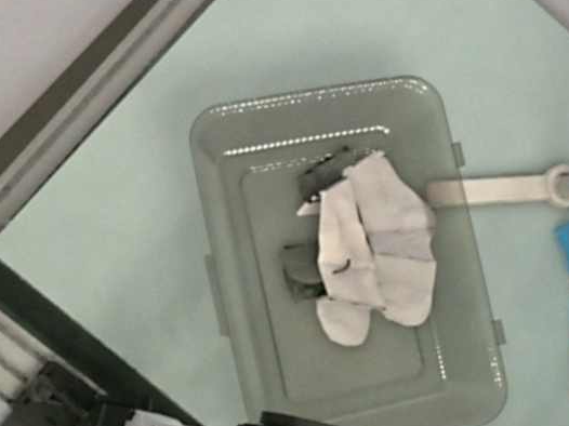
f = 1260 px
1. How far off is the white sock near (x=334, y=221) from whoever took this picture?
around 4.8 ft
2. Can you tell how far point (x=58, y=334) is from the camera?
around 4.8 ft
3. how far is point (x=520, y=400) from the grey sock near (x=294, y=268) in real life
around 1.1 ft
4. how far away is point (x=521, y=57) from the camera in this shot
around 5.4 ft
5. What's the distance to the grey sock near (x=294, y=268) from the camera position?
around 4.8 ft
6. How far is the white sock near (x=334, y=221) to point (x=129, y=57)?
around 1.1 ft
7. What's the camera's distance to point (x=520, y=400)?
around 5.1 ft
